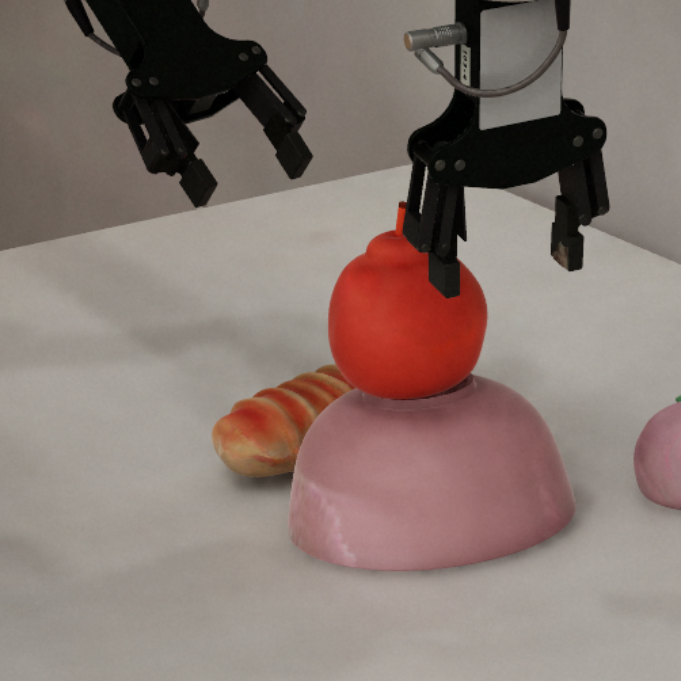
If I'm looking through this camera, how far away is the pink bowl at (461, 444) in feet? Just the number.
5.3
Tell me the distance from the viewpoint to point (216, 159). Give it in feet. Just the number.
9.2
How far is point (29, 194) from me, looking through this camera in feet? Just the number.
10.9
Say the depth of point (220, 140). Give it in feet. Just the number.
9.1
